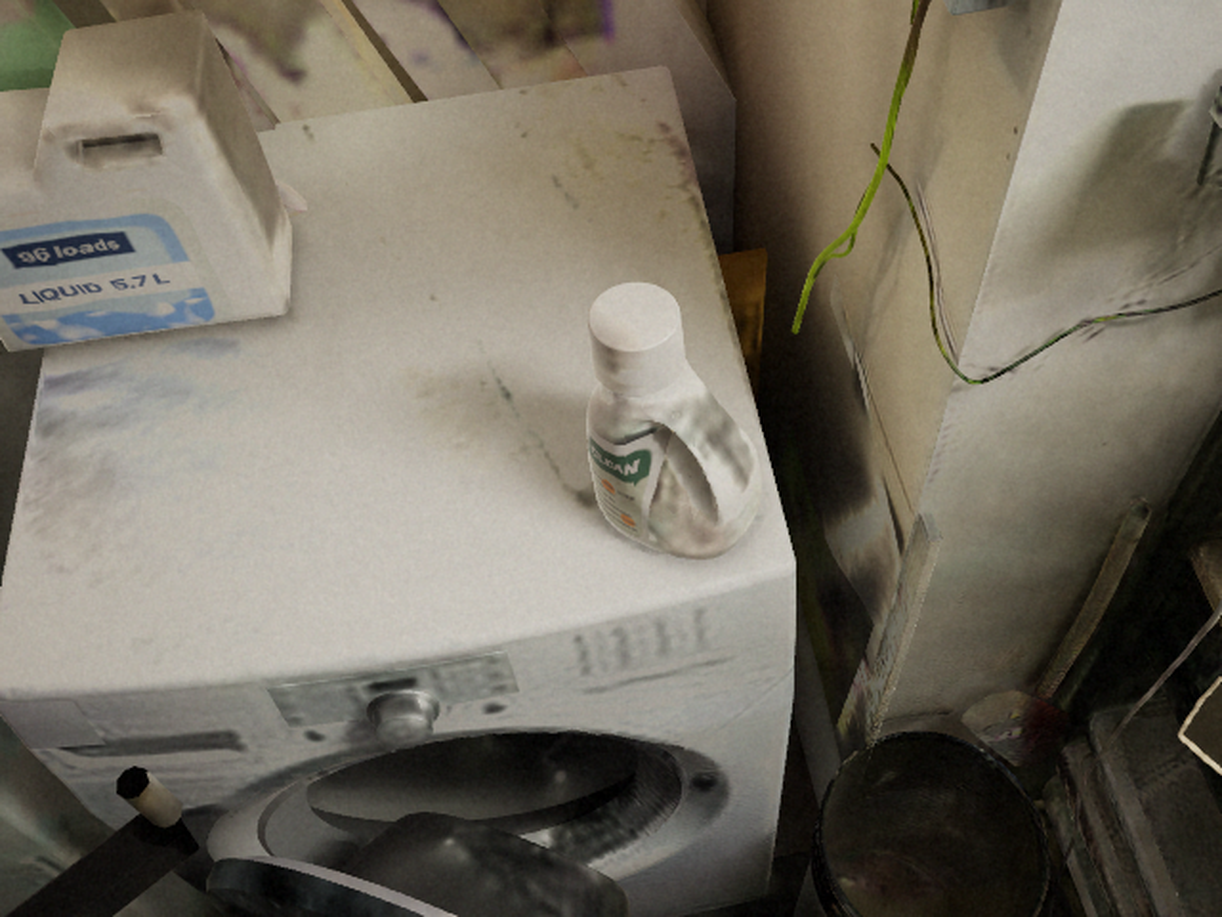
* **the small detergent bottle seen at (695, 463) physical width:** 11.2 cm
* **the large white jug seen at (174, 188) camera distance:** 105.6 cm
